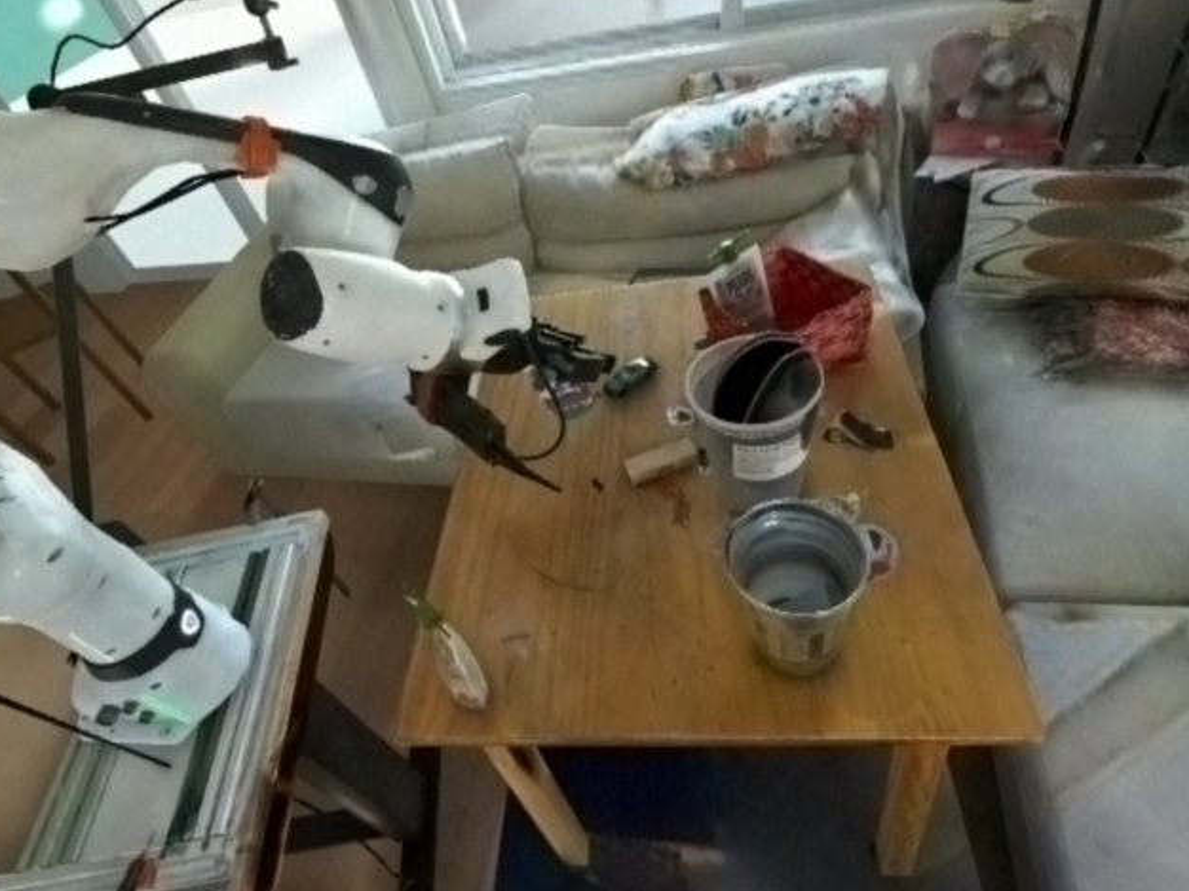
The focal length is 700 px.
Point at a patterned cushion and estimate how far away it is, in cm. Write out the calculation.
Location: (1113, 242)
Opposite edges: (1099, 301), (1103, 165)
Span in pixels = sqrt((1103 - 1099)^2 + (301 - 165)^2) = 136 px
Physical span: about 28.0 cm
Depth = focal length * physical span / span in pixels = 700 * 28.0 / 136 = 144.1 cm
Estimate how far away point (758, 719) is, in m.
0.539
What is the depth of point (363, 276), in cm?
52.9
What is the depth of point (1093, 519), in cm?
119.4
